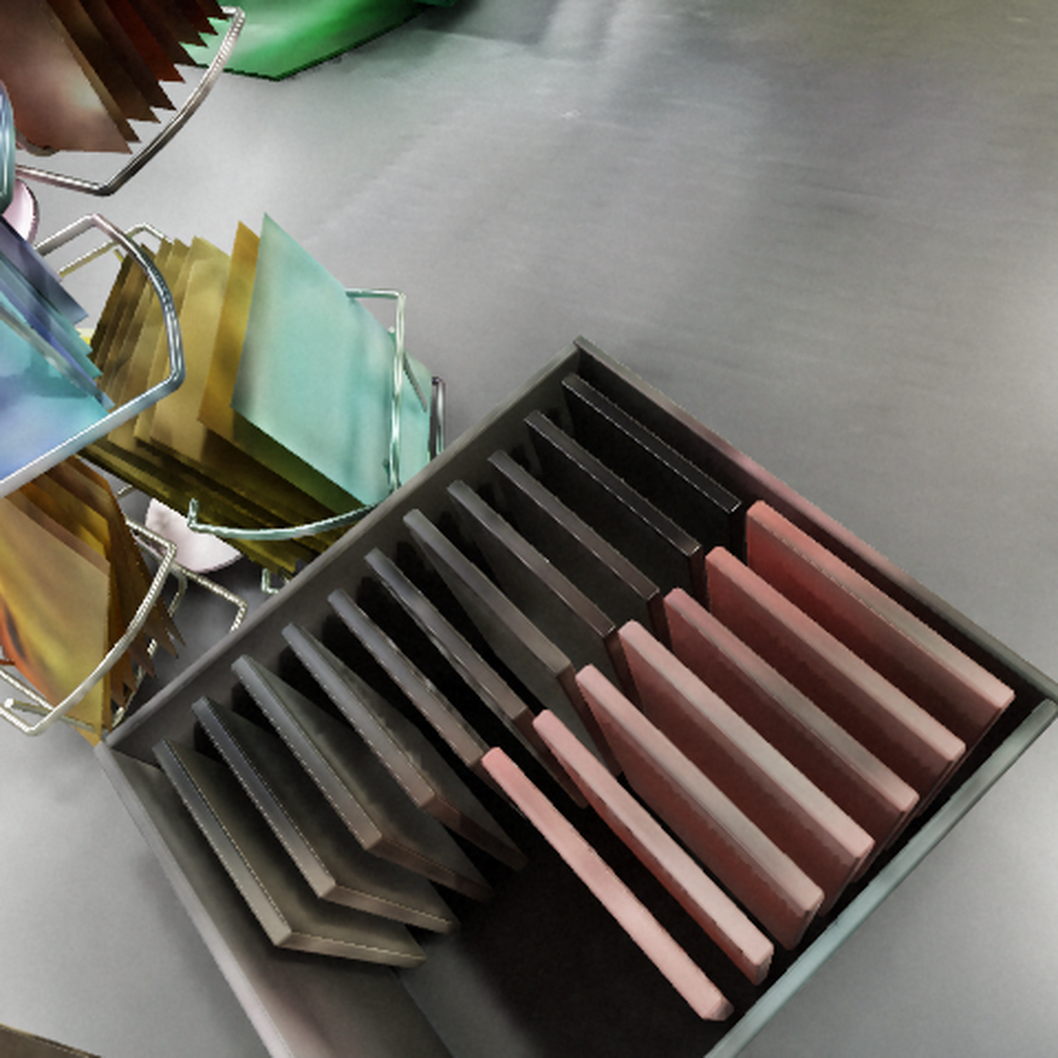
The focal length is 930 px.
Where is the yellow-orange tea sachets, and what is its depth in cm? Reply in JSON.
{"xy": [45, 644], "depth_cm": 25.6}
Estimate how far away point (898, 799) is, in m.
0.14
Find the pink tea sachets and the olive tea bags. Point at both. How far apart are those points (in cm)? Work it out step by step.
Pink tea sachets: at (787, 688), depth ≈ 15.3 cm
Olive tea bags: at (221, 508), depth ≈ 25.2 cm
Gap across the image ≈ 12.9 cm
Depth gap = 25.2 - 15.3 = 9.9 cm
Total distance = √(gap across the image² + depth gap²) = √(12.9² + 9.9²) = 16.3 cm
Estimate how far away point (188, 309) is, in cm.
24.3
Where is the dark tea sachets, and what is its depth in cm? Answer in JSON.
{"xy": [307, 827], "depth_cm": 17.0}
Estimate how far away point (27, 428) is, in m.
0.16
